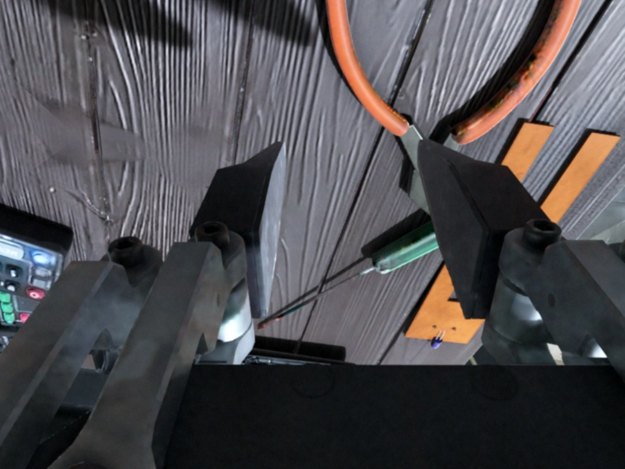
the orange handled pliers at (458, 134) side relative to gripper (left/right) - right
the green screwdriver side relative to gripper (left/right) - right
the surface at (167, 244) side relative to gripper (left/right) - left
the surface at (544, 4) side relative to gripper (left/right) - right
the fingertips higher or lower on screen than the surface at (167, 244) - higher
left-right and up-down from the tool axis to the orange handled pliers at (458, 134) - 0.043 m to the right and 0.011 m down
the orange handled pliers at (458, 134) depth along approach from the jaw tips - 0.043 m
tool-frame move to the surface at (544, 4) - 0.062 m to the right, 0.034 m up and 0.042 m forward
